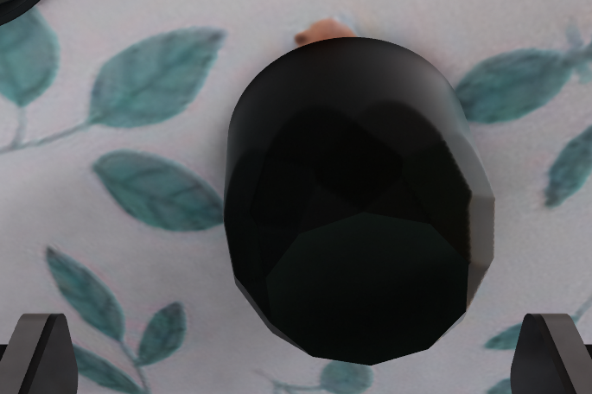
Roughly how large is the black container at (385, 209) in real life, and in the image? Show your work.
Actual size ≈ 8.9 cm
Opposite edges: (358, 37), (358, 363)
Apparent size = 363 − 37 = 326 px
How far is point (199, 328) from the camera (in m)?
0.26
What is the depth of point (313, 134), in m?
0.17
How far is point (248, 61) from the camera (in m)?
0.21
